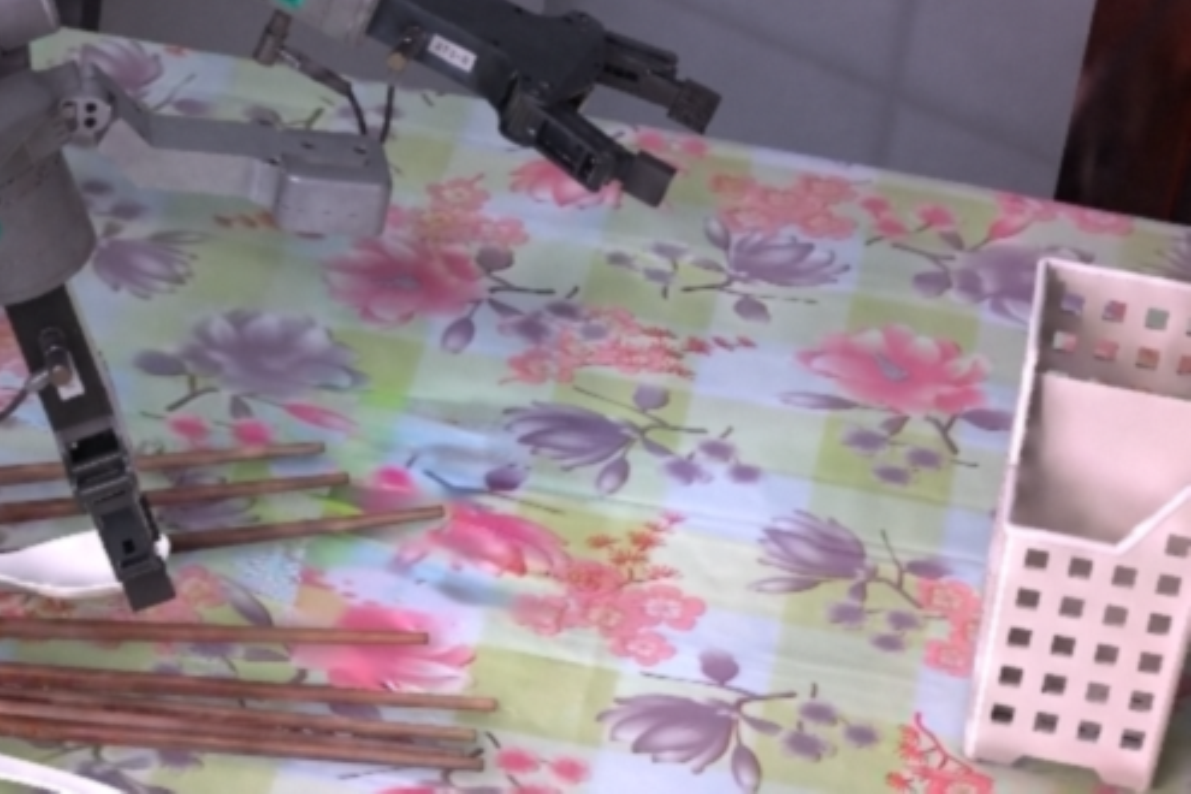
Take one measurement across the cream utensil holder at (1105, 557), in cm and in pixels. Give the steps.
Actual size ~ 20.8 cm
Edge pixels: (1061, 762), (1144, 274)
Size in the image = sqrt((1144 - 1061)**2 + (762 - 274)**2) = 495 px
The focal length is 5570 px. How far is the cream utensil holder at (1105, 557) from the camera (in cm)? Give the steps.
Distance = focal length * actual size / size in the image = 5570 * 20.8 / 495 = 234.1 cm
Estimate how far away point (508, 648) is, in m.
2.26
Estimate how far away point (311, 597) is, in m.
2.28
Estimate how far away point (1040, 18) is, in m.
3.60
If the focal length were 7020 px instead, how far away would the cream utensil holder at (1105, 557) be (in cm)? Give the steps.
Distance = focal length * actual size / size in the image = 7020 * 20.8 / 495 = 295.0 cm
